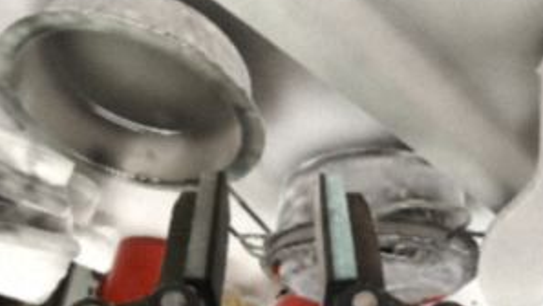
Prompt: Still short of the steel colander @ (395, 231) after the jaws advance 24mm straight ahead? Write 1 for yes and 0 for no.
Response: 0

Prompt: Relative to the gripper, how far over to the left or right is the small round metal container @ (77, 87)?
Response: Left by 83mm.

Prompt: How far across, left or right, is the steel colander @ (395, 231) from the jaws?
Response: Right by 46mm.

Prompt: How far left or right of the fingertips is the surface at (383, 140)?
Response: Right by 46mm.

Prompt: Would the hand remain short of the small round metal container @ (77, 87) following a 90mm forward move along its axis? Write 1 for yes and 0 for no.
Response: 0

